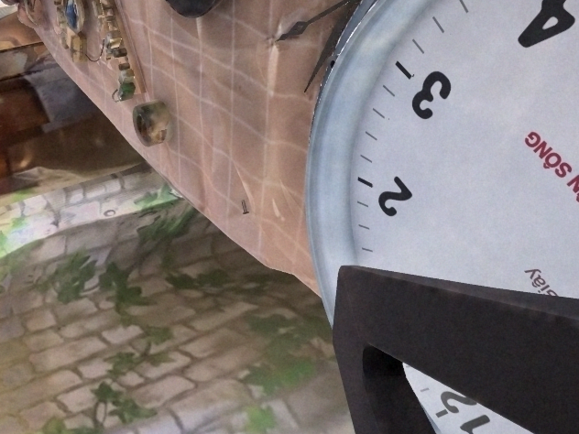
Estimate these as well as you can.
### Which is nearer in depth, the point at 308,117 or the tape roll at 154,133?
the point at 308,117

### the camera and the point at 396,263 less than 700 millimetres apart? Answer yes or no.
yes

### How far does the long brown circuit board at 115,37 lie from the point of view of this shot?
548 millimetres

